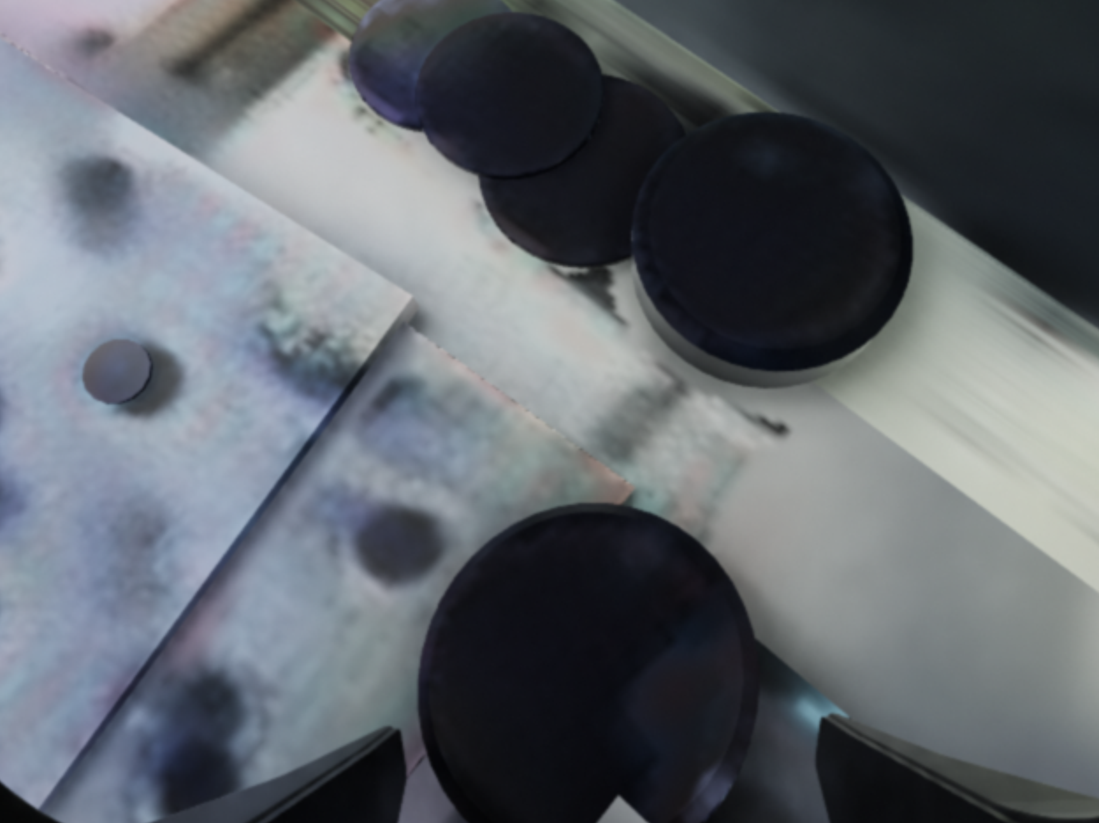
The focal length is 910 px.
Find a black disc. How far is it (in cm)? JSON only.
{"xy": [591, 618], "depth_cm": 15.6}
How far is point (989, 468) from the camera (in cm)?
18.7
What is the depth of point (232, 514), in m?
0.176
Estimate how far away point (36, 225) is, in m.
0.192
